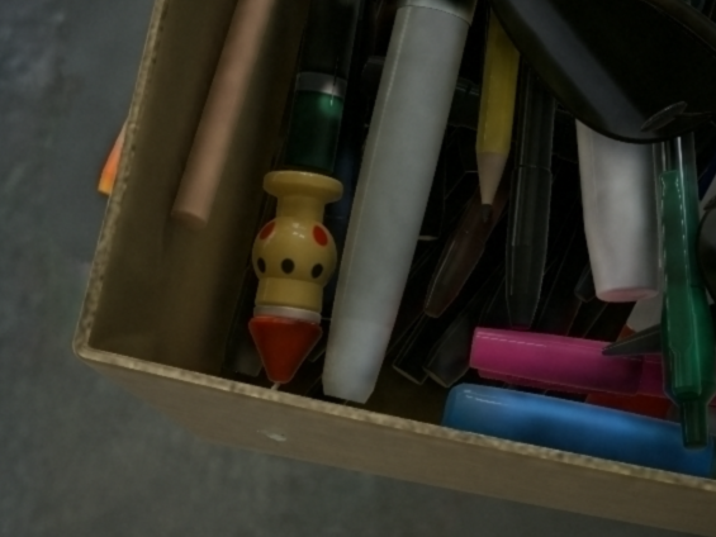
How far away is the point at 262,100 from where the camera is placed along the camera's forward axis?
33.3cm

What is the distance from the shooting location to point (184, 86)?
0.267 metres

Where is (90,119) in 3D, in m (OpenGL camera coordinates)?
(-0.158, 0.088, -0.878)

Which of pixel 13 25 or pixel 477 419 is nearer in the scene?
pixel 477 419

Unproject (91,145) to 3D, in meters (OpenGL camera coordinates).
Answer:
(-0.157, 0.073, -0.875)

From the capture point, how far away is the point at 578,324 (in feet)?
1.086

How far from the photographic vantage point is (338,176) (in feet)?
1.060

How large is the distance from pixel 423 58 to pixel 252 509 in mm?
538

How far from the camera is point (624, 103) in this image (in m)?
0.289

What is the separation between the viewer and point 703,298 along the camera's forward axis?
0.274m

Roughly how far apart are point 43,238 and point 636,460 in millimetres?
639

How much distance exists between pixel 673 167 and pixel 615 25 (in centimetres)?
3.2

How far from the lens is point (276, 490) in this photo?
2.642ft

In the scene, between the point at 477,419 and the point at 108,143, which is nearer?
the point at 477,419

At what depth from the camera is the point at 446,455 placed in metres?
0.246

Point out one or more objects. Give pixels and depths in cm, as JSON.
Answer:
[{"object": "black pen", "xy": [525, 180], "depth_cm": 30.0}, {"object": "green ballpoint", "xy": [673, 209], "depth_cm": 27.7}, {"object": "yellow pencil", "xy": [507, 70], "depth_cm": 30.5}, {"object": "marker", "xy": [351, 370], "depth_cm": 29.8}]

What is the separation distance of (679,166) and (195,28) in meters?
0.096

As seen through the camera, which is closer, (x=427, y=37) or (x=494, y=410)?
(x=494, y=410)
